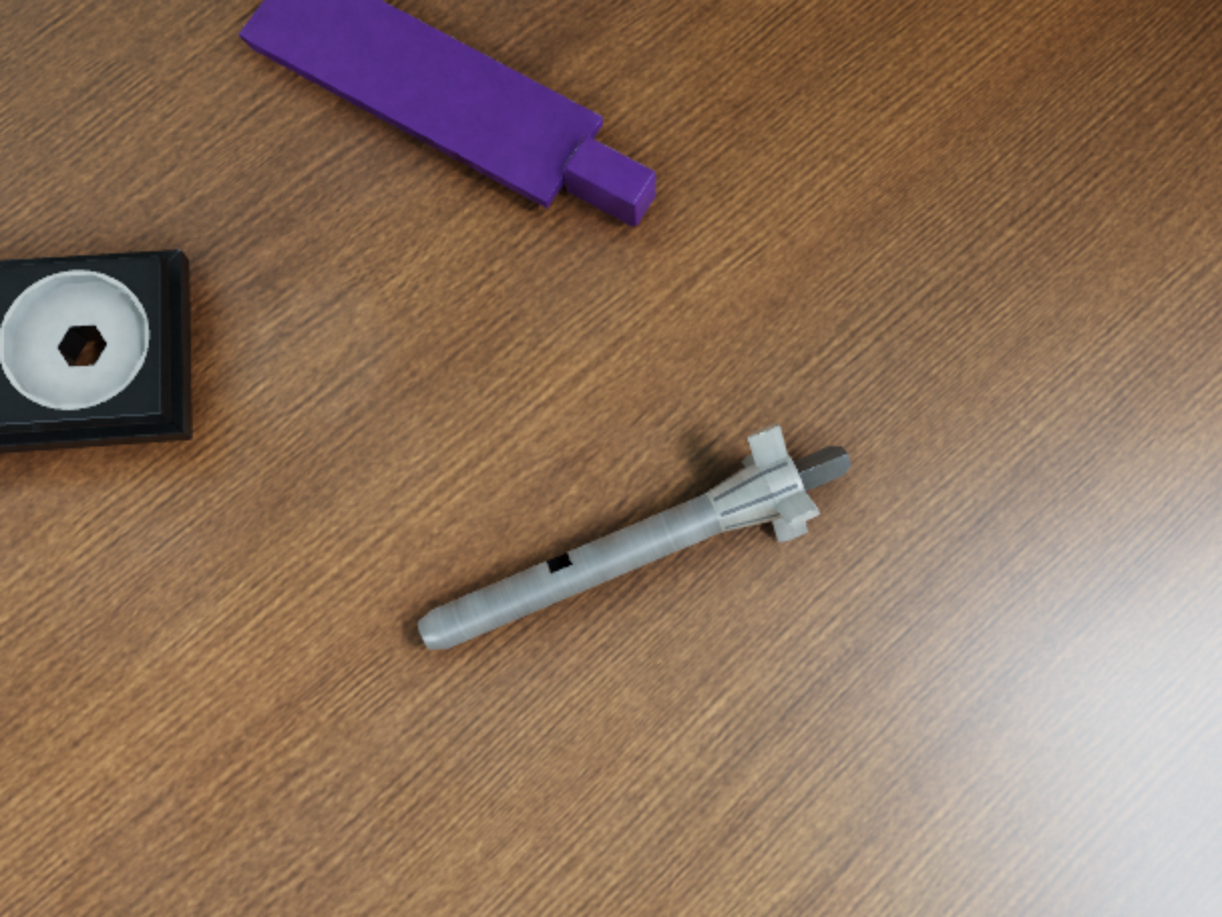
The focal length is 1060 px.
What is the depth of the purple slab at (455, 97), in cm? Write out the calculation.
Physical size ≈ 3.5 cm
Edges: (430, 146), (480, 52)
Apparent size = √((480 − 430)² + (146 − 52)²) = 106 px
Depth = focal length × physical size / apparent size = 1060 × 3.5 / 106 = 35.0 cm
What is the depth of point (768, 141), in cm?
34.1
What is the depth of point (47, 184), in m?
0.33
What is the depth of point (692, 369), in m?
0.33
